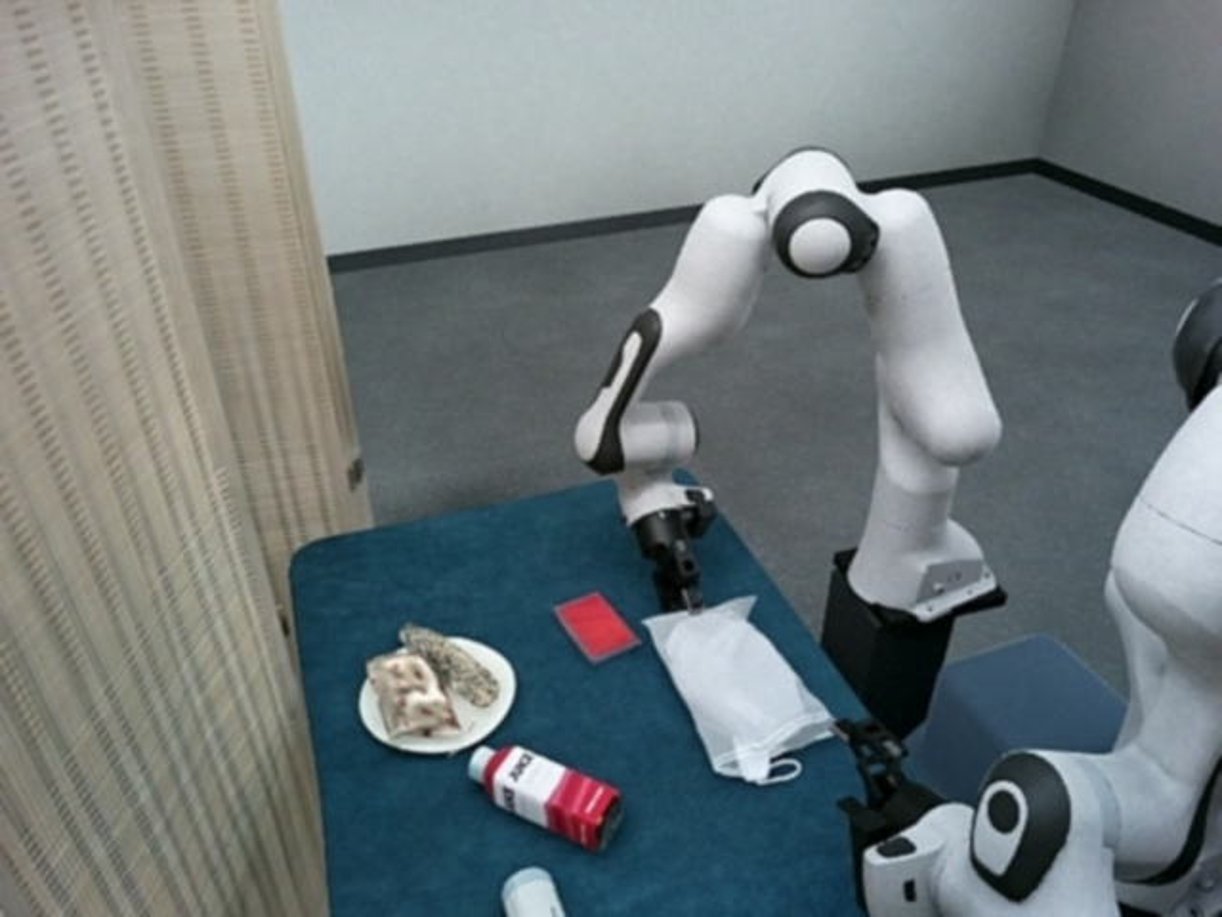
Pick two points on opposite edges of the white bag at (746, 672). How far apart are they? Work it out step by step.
Real size ~ 14.2 cm
Edges: (687, 702), (780, 657)
Size in pixels = sqrt((780 - 687)**2 + (702 - 657)**2) = 103 px
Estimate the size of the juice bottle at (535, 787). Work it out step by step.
Real size ~ 17.3 cm
Edges: (487, 764), (618, 826)
Size in pixels = sqrt((618 - 487)**2 + (826 - 764)**2) = 145 px
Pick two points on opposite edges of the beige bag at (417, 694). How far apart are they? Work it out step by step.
Real size ~ 9.4 cm
Edges: (378, 708), (444, 686)
Size in pixels = sqrt((444 - 378)**2 + (708 - 686)**2) = 70 px
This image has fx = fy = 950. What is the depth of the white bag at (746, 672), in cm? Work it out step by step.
Distance from the camera = focal length * real size / size in pixels = 950 * 14.2 / 103 = 131.0 cm
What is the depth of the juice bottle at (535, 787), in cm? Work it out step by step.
Distance from the camera = focal length * real size / size in pixels = 950 * 17.3 / 145 = 113.3 cm
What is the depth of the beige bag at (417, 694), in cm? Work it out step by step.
Distance from the camera = focal length * real size / size in pixels = 950 * 9.4 / 70 = 127.6 cm
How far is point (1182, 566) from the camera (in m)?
0.640
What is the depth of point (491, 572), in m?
1.528
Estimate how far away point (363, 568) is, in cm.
153.7
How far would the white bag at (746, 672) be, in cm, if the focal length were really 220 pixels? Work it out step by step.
Distance from the camera = focal length * real size / size in pixels = 220 * 14.2 / 103 = 30.3 cm
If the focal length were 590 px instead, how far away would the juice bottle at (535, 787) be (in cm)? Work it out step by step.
Distance from the camera = focal length * real size / size in pixels = 590 * 17.3 / 145 = 70.4 cm
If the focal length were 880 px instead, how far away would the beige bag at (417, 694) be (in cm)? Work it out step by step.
Distance from the camera = focal length * real size / size in pixels = 880 * 9.4 / 70 = 118.2 cm
